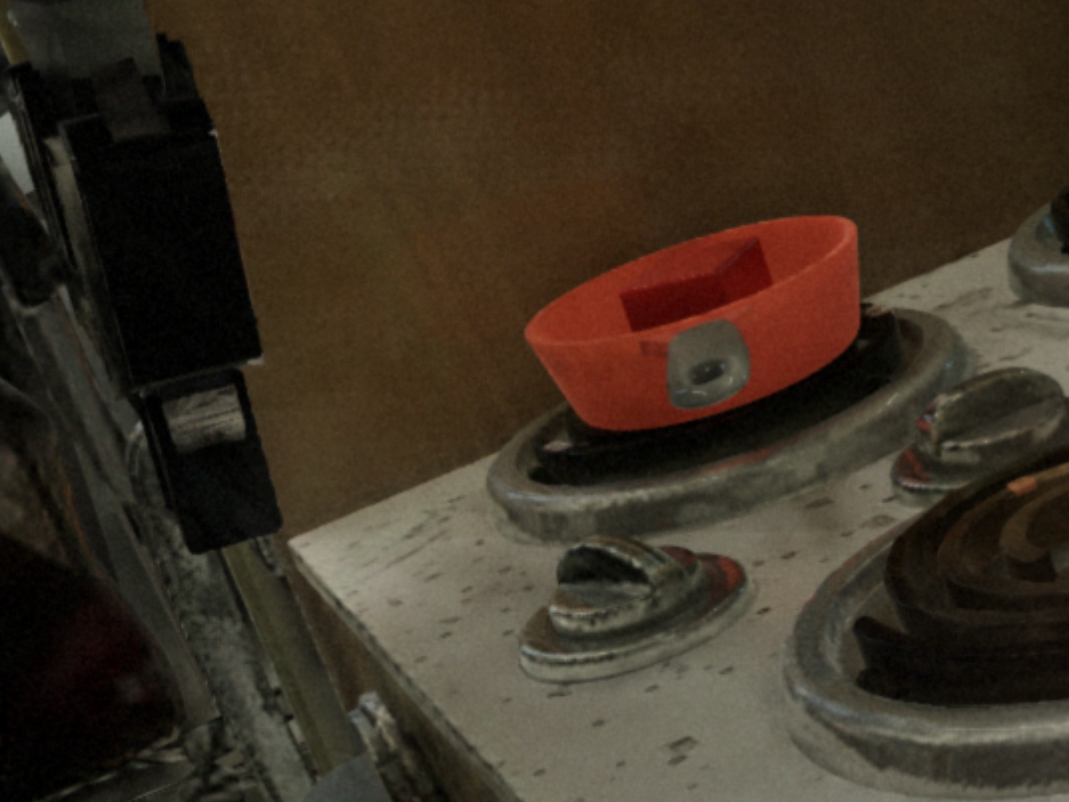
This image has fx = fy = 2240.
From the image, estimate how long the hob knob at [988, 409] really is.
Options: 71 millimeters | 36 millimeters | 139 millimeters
36 millimeters

